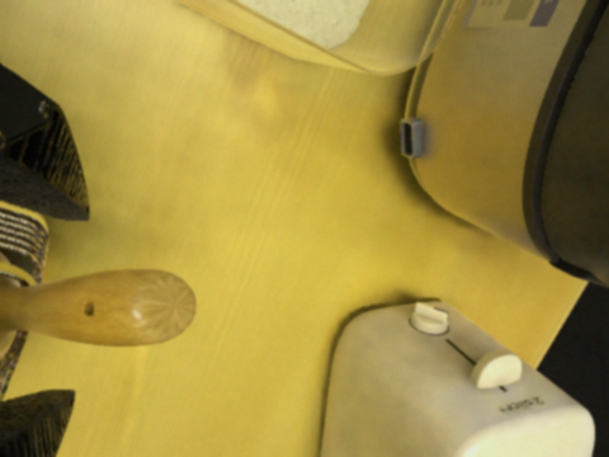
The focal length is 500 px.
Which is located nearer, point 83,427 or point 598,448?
point 83,427

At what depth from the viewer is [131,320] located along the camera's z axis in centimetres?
17.0

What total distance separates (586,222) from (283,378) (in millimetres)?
286

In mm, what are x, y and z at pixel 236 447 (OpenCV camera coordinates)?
(-62, 199, 448)

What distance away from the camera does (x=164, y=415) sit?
1.331 feet

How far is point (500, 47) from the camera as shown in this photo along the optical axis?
277 mm

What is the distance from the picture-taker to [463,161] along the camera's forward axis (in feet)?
0.990

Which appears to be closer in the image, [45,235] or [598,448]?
[45,235]

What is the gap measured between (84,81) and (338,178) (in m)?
0.193

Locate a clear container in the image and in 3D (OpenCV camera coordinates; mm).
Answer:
(411, 28), at (58, -108, 272)

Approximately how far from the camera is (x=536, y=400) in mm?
338

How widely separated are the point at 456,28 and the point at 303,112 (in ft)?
0.371

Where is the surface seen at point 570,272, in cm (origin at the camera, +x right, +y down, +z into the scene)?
(14.4, 2.4, 27.8)

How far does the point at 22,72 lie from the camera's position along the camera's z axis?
0.283 metres

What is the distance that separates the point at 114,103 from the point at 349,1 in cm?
16.1

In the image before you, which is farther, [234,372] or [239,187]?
[234,372]

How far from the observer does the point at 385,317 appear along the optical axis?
0.423 meters

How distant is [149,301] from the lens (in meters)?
0.173
